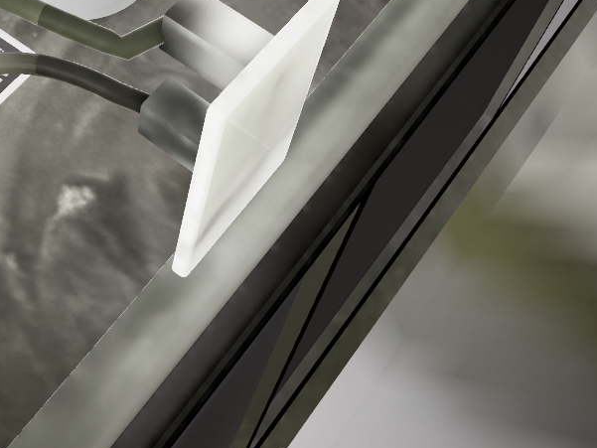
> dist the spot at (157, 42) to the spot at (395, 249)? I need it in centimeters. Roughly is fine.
111 cm
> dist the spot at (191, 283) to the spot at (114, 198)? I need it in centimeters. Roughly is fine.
14 cm
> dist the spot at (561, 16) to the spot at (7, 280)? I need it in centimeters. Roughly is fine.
130 cm
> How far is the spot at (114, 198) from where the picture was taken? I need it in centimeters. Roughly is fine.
58 cm
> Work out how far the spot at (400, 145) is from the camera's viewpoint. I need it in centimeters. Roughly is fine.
63 cm
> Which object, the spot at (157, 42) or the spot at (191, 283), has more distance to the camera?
The spot at (191, 283)
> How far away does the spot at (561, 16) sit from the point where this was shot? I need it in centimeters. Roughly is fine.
169 cm
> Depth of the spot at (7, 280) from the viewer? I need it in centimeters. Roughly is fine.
55 cm
